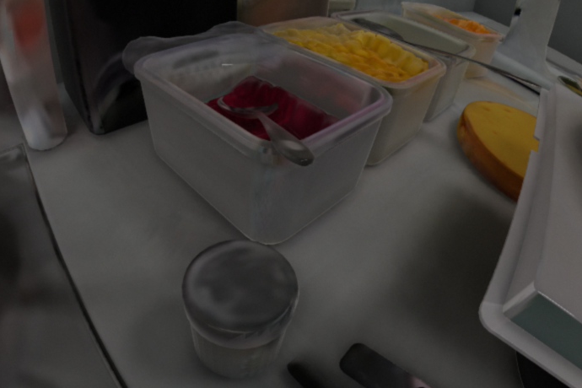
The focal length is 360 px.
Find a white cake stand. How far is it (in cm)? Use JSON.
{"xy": [545, 272], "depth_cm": 8.6}
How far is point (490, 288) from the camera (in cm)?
9.9
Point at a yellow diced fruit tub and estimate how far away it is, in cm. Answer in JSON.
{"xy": [406, 114], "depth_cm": 34.7}
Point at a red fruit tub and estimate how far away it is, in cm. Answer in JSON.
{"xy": [234, 53], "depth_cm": 31.3}
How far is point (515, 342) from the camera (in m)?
0.082
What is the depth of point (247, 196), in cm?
25.5
